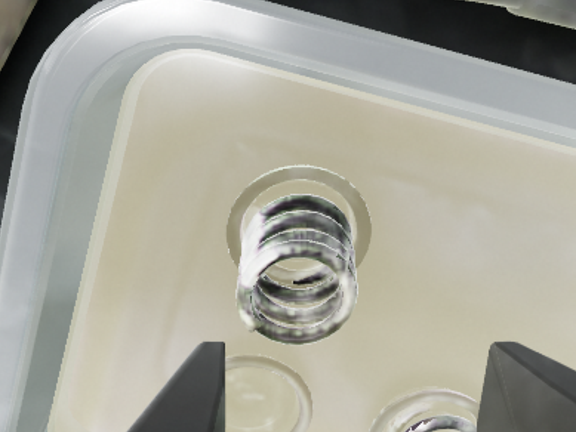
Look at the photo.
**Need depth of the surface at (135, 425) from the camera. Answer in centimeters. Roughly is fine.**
Around 6cm.

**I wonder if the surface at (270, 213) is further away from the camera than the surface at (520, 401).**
Yes.

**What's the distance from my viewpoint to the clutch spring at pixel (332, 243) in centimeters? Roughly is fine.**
Around 11cm.

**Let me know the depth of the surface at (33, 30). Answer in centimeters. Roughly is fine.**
Around 12cm.

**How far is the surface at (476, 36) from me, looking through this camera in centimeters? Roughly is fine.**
Around 12cm.

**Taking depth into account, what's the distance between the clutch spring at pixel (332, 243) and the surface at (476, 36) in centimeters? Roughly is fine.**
Around 4cm.

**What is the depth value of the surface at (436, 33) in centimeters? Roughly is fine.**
Around 12cm.

